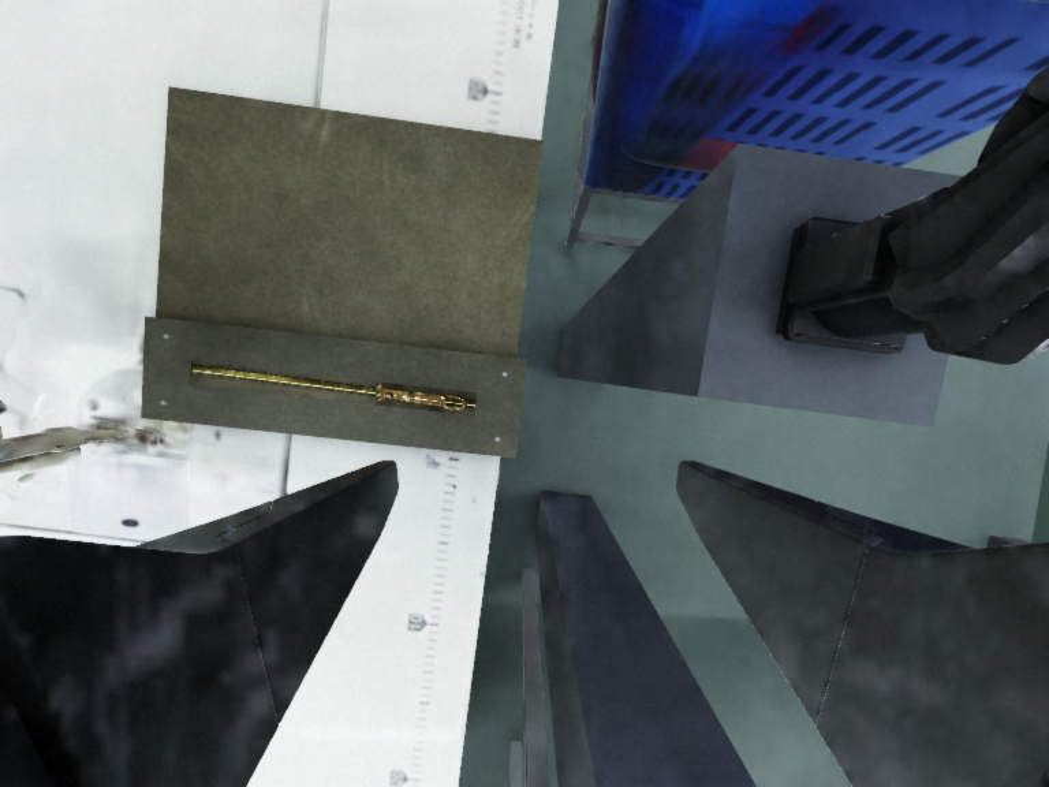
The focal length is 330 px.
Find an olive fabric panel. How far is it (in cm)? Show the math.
Position in the image: (407, 212)
Edge pixels: (162, 201), (529, 247)
Apparent span = √((529 - 162)² + (247 - 201)²) = 370 px
Actual span ≈ 19.6 cm
Depth = focal length · actual span / apparent span = 330 · 19.6 / 370 = 17.5 cm
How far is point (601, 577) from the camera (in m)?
0.550
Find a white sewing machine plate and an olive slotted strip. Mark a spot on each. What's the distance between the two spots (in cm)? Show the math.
White sewing machine plate: at (96, 491), depth ≈ 18.6 cm
Olive slotted strip: at (228, 343), depth ≈ 17.7 cm
Difference across the image ≈ 11.6 cm
Depth difference = 18.6 - 17.7 = 0.9 cm
Distance = √(difference across the image² + depth difference²) = √(11.6² + 0.9²) = 11.6 cm
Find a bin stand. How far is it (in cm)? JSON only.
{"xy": [577, 219], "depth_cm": 67.9}
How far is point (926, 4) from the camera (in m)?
0.217
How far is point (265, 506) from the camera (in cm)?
6.5
